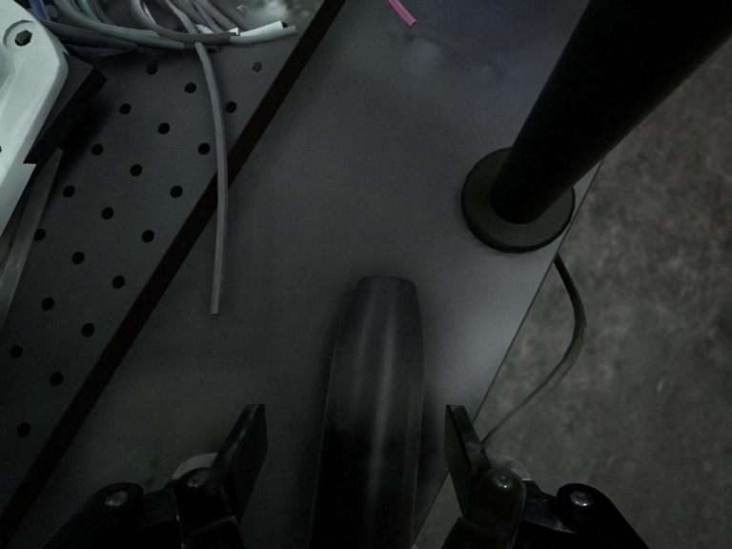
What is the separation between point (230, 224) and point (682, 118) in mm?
1271

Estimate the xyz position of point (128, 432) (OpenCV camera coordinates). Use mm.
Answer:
(-113, 75, 188)

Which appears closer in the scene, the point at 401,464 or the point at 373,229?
the point at 401,464

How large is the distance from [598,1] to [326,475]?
156 millimetres

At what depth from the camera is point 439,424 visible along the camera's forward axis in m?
0.176

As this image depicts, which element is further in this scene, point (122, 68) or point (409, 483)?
point (122, 68)

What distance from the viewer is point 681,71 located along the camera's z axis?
7.8 centimetres

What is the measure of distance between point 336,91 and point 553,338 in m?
0.896

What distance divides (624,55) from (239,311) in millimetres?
174

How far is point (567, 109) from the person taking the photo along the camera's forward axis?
100 mm

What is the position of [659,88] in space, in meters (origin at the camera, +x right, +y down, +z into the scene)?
(0.062, -0.039, 0.083)

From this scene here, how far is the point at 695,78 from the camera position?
1.043 m

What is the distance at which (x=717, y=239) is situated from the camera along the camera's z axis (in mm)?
951

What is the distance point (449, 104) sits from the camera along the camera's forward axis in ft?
0.672

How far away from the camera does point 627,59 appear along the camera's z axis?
7.8cm

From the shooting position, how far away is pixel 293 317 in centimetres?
19.1
